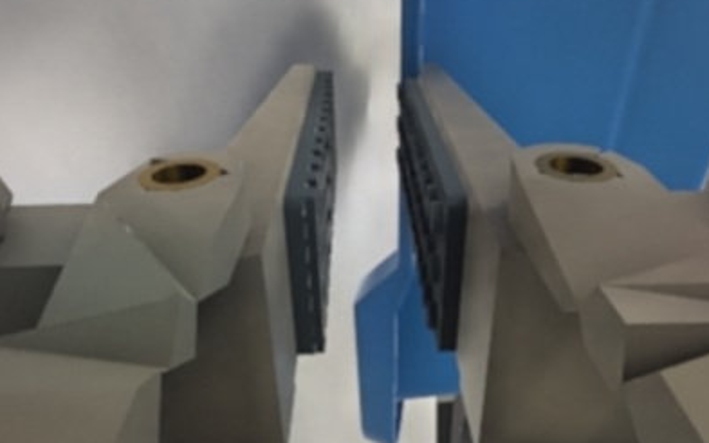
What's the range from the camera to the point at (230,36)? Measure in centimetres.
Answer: 24.5 centimetres.
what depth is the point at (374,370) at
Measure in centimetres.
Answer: 13.7 centimetres.
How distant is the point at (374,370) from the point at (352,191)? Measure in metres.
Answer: 0.203 metres.
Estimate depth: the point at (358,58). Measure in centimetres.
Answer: 40.5 centimetres.
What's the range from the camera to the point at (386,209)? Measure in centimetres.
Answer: 38.2 centimetres.
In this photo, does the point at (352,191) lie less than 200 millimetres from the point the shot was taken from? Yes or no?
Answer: No.
